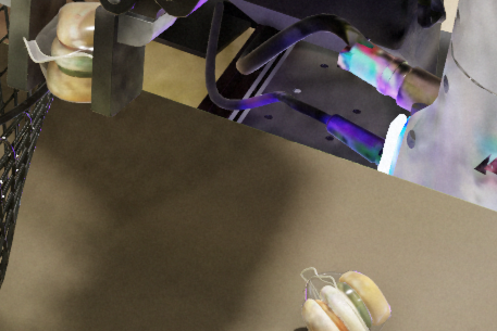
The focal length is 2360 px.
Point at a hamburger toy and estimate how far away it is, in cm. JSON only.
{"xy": [357, 303], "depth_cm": 88.1}
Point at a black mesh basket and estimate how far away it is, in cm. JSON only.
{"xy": [21, 170], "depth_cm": 85.9}
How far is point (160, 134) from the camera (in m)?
1.025
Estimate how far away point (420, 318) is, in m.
0.921
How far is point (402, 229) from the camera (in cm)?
97.7
